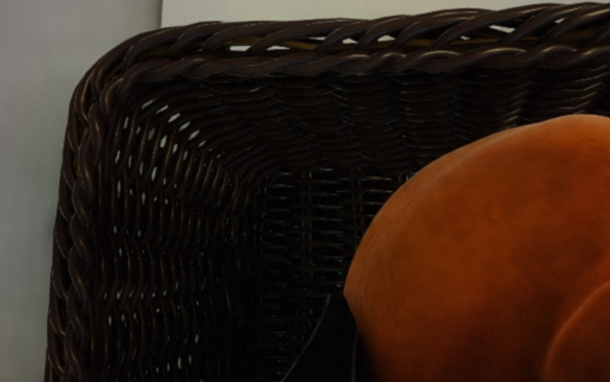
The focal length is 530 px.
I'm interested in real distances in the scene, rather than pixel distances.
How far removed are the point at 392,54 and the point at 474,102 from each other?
0.121 feet

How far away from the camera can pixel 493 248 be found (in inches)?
3.08

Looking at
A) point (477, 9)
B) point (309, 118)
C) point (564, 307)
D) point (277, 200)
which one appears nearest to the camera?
point (564, 307)

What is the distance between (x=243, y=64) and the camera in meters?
0.164

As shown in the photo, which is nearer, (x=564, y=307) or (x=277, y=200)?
(x=564, y=307)

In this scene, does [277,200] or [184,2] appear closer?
[277,200]

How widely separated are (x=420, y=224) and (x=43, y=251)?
0.606 ft

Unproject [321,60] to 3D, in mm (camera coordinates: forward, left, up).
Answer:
(157, -5, 39)

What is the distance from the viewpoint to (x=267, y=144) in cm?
22.5

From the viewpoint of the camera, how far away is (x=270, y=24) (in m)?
0.161

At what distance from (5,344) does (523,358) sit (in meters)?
0.199

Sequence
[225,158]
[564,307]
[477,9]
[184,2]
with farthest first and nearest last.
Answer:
1. [184,2]
2. [225,158]
3. [477,9]
4. [564,307]

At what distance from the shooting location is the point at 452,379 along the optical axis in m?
0.082

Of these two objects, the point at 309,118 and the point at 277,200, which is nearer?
the point at 309,118

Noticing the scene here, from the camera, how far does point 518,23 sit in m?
0.147

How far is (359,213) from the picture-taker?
234mm

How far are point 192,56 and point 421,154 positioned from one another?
0.323 ft

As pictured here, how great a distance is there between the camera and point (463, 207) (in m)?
0.084

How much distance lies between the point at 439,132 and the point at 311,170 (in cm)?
6.6

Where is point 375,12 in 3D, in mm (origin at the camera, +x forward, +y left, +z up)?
(251, -34, 85)

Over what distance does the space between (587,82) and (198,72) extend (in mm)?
117

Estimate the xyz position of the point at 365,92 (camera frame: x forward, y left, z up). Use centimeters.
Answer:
(17.6, -2.0, 3.3)

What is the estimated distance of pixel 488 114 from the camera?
0.178 meters
